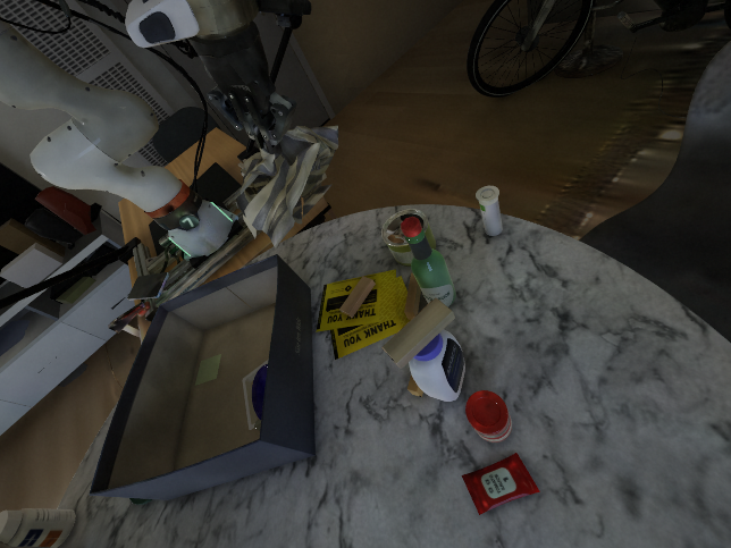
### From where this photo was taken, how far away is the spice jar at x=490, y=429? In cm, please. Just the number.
34.4

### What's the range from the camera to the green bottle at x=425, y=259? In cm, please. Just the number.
42.5

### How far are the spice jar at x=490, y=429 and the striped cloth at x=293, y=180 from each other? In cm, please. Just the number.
40.2

